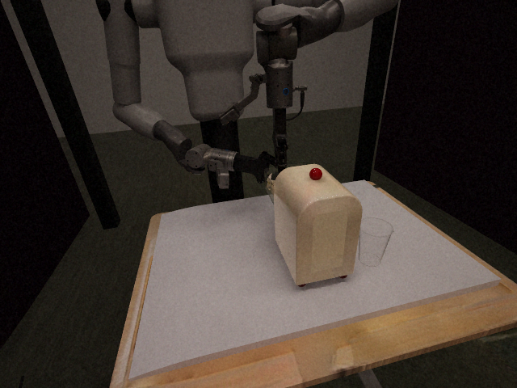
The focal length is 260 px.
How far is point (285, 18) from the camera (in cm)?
47.8
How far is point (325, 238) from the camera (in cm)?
48.4
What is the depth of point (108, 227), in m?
1.998
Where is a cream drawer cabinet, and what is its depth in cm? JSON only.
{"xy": [308, 240], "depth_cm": 47.8}
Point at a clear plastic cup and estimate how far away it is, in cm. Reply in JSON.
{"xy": [370, 249], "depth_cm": 56.3}
